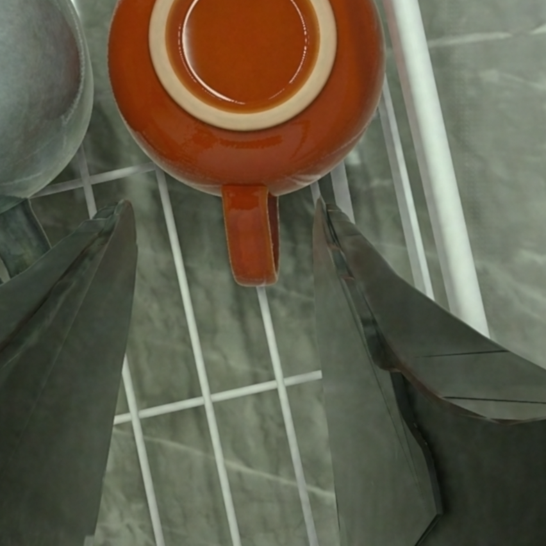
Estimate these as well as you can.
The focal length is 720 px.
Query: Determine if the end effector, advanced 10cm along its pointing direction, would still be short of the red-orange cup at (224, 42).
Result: no
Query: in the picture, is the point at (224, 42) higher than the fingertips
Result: yes
